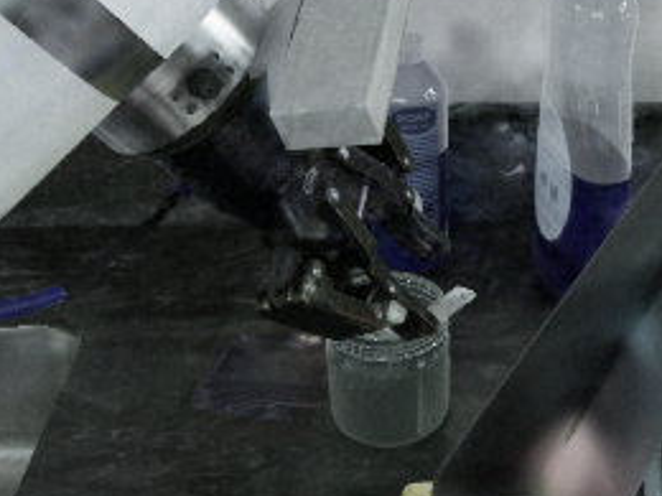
The camera is separated from the dish soap bottle located at (561, 253) by 0.75m.
Looking through the camera, the point at (288, 95) is about 0.39m away.
The range from the camera to the point at (541, 258) is 0.79m.
Seen from the camera, the point at (642, 253) lies at a depth of 0.29m.
